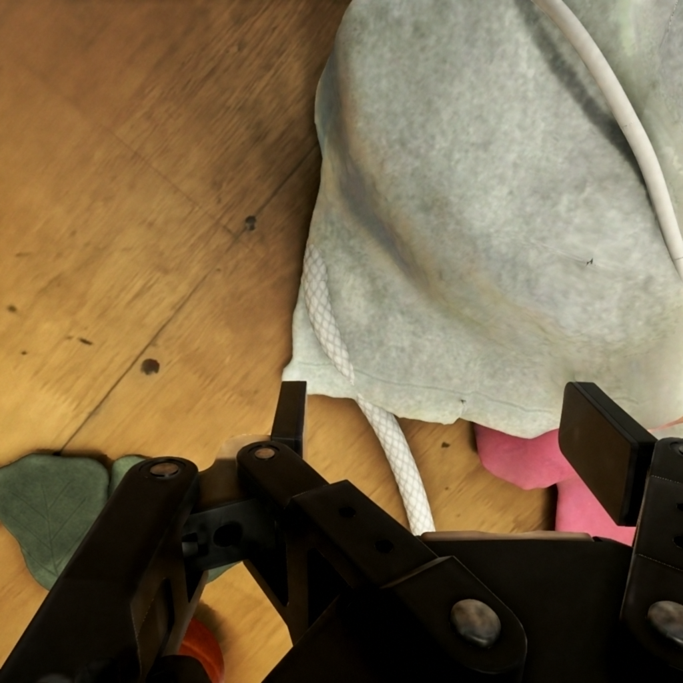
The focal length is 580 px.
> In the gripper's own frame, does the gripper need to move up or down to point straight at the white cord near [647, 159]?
The gripper should go up.
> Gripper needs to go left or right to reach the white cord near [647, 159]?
Right.
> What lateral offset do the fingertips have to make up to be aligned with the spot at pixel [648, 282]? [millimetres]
I'd say 84 mm to the right.
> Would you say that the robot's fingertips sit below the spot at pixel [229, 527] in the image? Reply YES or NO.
NO.
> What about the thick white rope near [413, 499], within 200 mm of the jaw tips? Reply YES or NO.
YES
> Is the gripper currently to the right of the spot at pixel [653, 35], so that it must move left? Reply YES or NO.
NO
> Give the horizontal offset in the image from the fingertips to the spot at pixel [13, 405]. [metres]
0.193 m to the left, approximately.
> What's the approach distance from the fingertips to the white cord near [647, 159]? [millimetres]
45 mm more.
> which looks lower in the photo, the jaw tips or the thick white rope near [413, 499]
The thick white rope near [413, 499] is lower in the photo.
